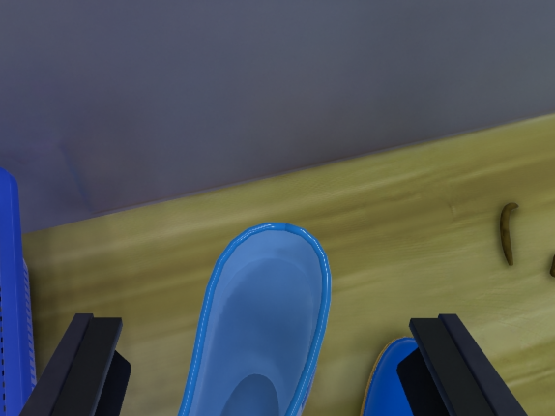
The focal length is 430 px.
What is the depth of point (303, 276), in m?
0.127
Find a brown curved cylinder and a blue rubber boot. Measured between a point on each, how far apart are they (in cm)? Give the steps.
Brown curved cylinder: pixel (507, 208), depth ≈ 41.2 cm
Blue rubber boot: pixel (285, 291), depth ≈ 14.6 cm
Difference in the image plane ≈ 24.4 cm
Depth difference = 41.2 - 14.6 = 26.6 cm
Total distance = sqrt(difference in the image plane^2 + depth difference^2) = sqrt(24.4^2 + 26.6^2) = 36.1 cm
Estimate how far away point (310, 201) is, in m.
0.425
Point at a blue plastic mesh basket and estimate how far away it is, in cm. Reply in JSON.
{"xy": [3, 224], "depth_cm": 30.3}
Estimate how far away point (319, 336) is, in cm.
10.1
